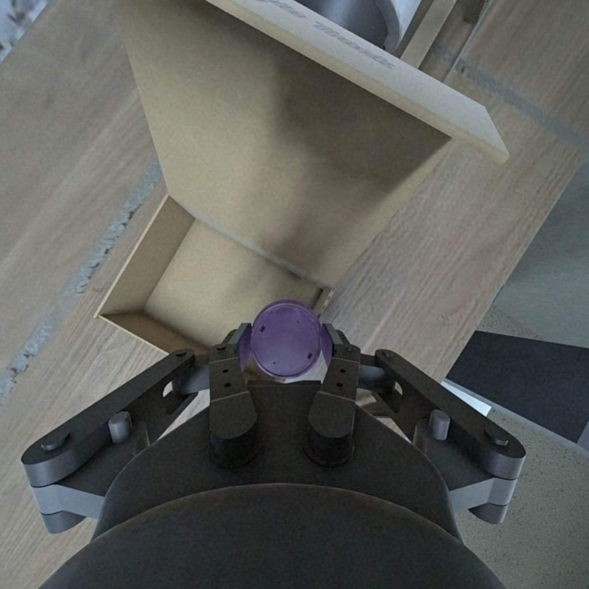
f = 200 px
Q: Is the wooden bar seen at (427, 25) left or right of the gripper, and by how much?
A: 183 mm to the right
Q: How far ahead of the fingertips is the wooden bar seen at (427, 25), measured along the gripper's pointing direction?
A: 185 mm
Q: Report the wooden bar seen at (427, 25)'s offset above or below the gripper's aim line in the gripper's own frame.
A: 347 mm up
